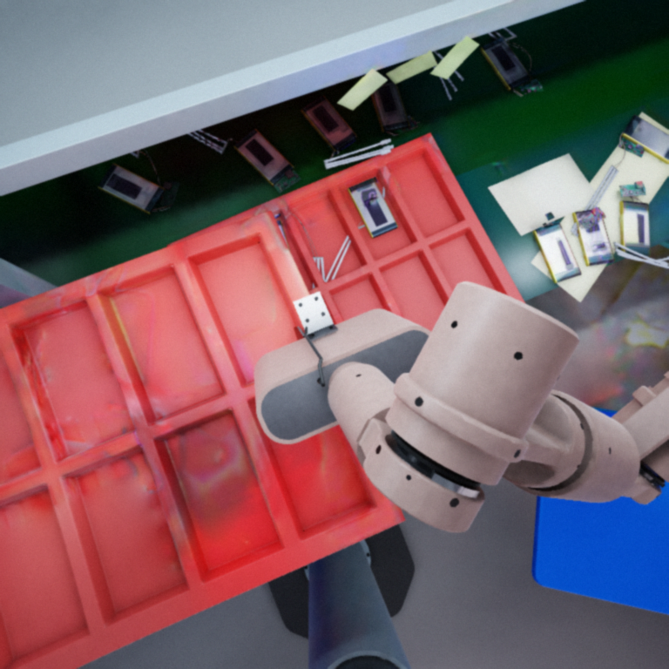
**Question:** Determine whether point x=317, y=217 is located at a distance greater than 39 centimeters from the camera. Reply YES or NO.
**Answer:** YES

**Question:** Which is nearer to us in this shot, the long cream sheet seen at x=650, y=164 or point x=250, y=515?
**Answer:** point x=250, y=515

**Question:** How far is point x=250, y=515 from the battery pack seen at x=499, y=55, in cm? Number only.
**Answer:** 100.9

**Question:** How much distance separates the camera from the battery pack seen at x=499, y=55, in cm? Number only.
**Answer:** 97.1

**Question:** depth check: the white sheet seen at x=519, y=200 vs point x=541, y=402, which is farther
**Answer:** white sheet seen at x=519, y=200

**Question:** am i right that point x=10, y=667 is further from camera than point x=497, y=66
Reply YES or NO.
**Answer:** NO

